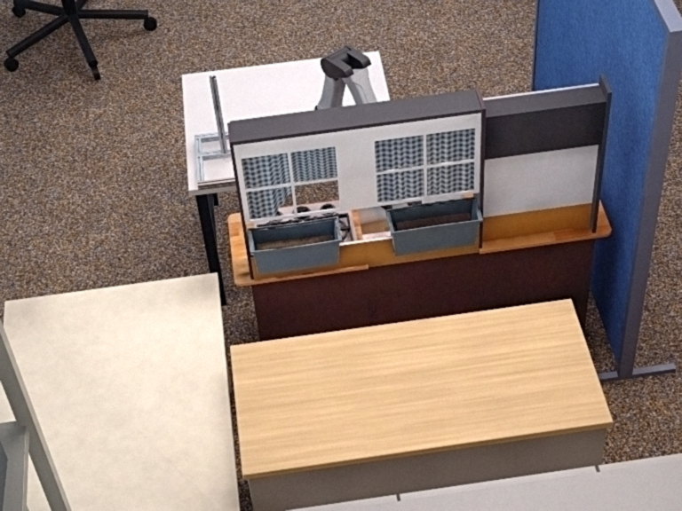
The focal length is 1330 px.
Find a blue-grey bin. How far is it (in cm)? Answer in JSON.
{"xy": [265, 233], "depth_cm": 373.2}
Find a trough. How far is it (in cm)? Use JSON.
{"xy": [424, 242], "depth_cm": 373.7}
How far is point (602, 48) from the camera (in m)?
3.812
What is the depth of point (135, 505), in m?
3.342
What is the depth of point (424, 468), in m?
3.367
